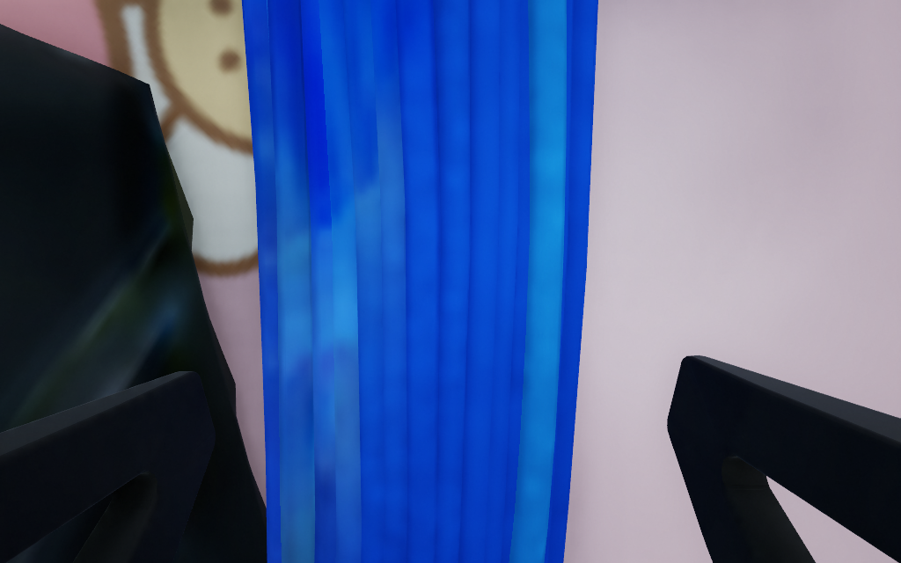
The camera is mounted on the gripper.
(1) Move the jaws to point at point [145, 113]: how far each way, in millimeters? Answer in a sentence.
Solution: For a straight-on approach to point [145, 113], shift the end effector 52mm to the left and 40mm up.
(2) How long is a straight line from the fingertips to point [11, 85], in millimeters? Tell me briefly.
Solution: Measured from the fingertips, point [11, 85] is 81mm away.
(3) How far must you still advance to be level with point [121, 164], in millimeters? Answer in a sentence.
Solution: In the pointing direction, the distance still to close between the jaws and point [121, 164] is 18mm.
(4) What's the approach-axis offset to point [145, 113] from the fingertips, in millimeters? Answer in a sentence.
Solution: The remaining forward travel before the fingers are even with point [145, 113] is 29mm.
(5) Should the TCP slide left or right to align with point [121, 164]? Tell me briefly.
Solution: Point [121, 164] is positioned to the gripper's left.
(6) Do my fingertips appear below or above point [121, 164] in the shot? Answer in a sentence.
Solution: The fingertips appear below point [121, 164] in the shot.
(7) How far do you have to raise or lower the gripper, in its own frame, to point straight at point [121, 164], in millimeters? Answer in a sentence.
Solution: In the tool frame, the up-or-down offset from the tool line to point [121, 164] is 33mm up.
